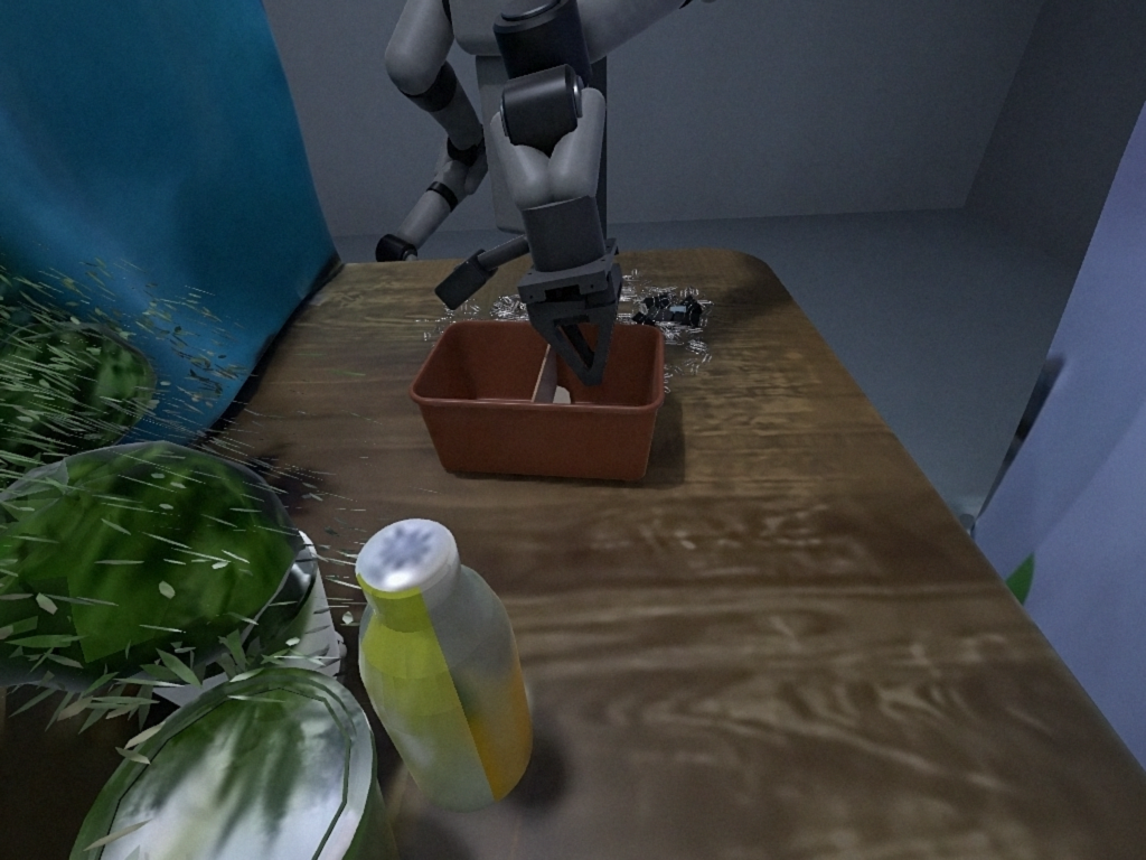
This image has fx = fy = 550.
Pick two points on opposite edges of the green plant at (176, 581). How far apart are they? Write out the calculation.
Real size ≈ 13.0 cm
Edges: (176, 704), (178, 444)
Size in pixels = √((178 - 176)² + (704 - 444)²) = 260 px
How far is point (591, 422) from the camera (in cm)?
44.2
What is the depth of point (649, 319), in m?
0.692
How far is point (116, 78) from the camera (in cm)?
50.7
